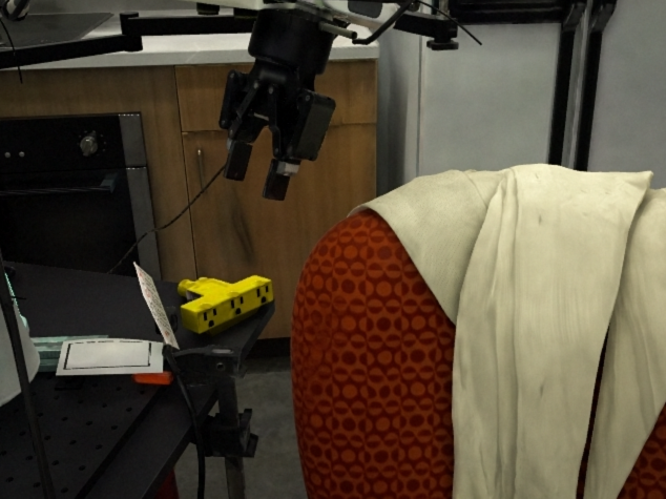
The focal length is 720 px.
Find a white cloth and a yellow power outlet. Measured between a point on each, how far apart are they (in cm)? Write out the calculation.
White cloth: at (494, 238), depth: about 59.4 cm
Yellow power outlet: at (213, 315), depth: about 79.0 cm
Offset across the image: about 28.5 cm
Depth offset = 79.0 - 59.4 = 19.6 cm
Straight-line distance = sqrt(offset across the image^2 + depth offset^2) = sqrt(28.5^2 + 19.6^2) = 34.6 cm
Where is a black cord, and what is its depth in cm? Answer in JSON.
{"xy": [199, 436], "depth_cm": 66.8}
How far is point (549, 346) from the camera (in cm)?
57.6
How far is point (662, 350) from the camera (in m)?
0.57
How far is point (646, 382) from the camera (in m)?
0.58
